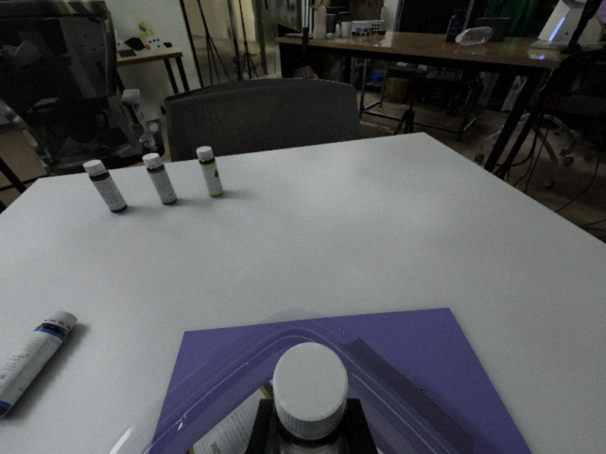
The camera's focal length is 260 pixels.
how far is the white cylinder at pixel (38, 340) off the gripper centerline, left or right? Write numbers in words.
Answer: left by two hundred twenty-seven millimetres
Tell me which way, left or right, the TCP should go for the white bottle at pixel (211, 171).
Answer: left
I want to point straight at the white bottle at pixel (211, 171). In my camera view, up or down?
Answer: up
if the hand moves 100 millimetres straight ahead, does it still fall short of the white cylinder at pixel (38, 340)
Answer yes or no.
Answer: yes
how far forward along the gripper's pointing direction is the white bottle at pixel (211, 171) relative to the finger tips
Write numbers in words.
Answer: two hundred ninety millimetres
